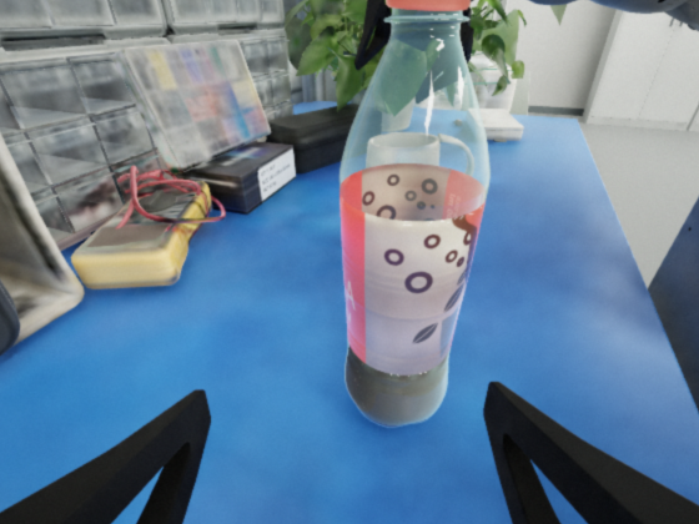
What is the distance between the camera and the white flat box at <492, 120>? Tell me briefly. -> Somewhere near 76.8 centimeters.
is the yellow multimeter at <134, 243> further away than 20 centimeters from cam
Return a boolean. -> True
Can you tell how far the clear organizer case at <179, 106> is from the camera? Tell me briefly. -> 43.1 centimeters or so.
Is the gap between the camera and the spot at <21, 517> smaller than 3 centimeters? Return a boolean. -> False
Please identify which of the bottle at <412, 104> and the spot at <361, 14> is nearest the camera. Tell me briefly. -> The bottle at <412, 104>, by the look of it.
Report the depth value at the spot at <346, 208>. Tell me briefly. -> 15.4 centimeters, roughly.
